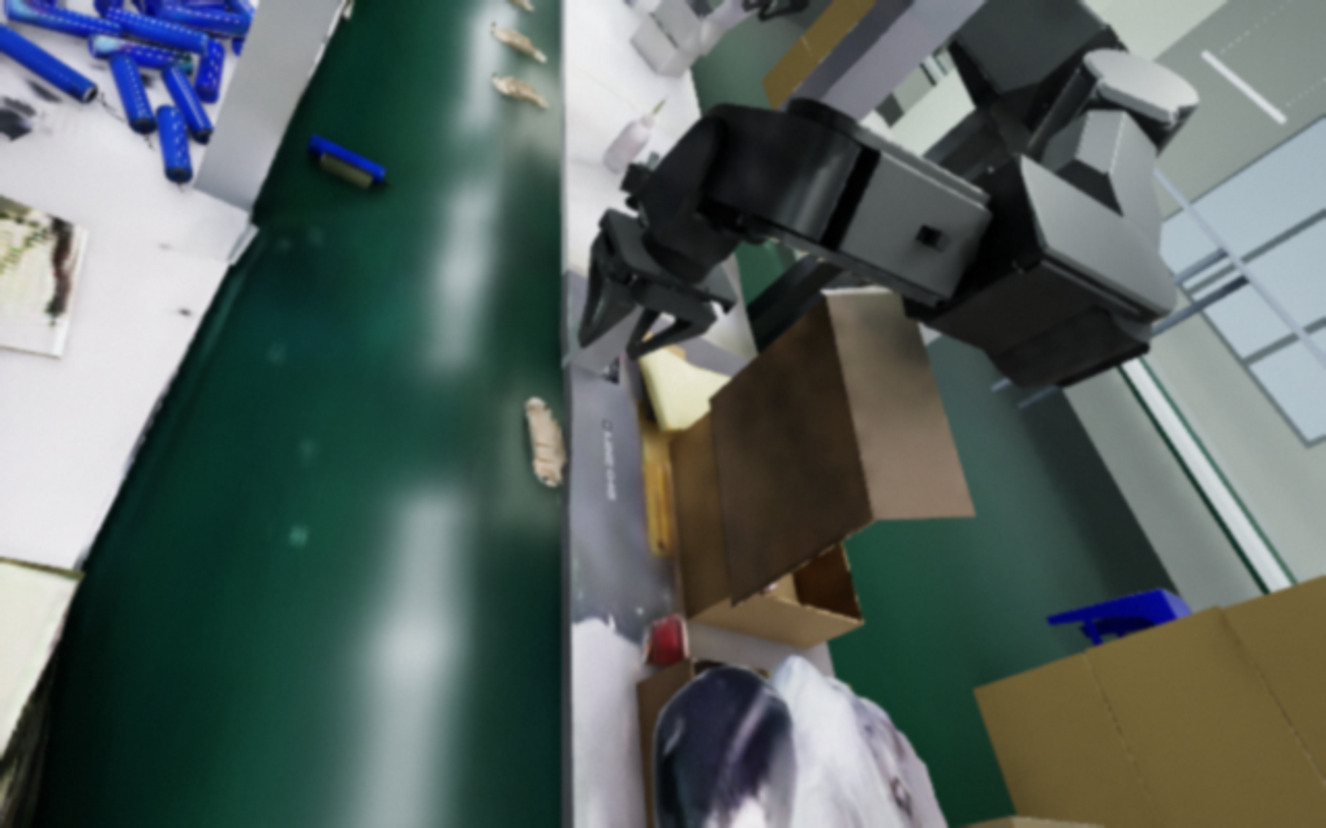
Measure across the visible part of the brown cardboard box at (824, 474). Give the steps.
Real span: about 29.3 cm
Opposite edges: (686, 607), (932, 371)
Span in pixels = sqrt((932 - 686)^2 + (607 - 371)^2) = 341 px
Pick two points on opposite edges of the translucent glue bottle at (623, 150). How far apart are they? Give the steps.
Real span: about 7.6 cm
Opposite edges: (608, 169), (643, 126)
Span in pixels = sqrt((643 - 608)^2 + (169 - 126)^2) = 55 px
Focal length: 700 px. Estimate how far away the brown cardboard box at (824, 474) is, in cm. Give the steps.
Depth = focal length * real span / span in pixels = 700 * 29.3 / 341 = 60.1 cm
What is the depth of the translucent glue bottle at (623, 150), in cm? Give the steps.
Depth = focal length * real span / span in pixels = 700 * 7.6 / 55 = 96.7 cm
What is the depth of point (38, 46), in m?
0.500
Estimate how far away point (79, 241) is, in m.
0.459
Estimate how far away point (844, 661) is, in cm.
198.4
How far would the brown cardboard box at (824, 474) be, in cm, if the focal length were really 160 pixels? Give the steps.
Depth = focal length * real span / span in pixels = 160 * 29.3 / 341 = 13.7 cm
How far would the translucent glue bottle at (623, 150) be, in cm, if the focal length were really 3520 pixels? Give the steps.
Depth = focal length * real span / span in pixels = 3520 * 7.6 / 55 = 486.4 cm
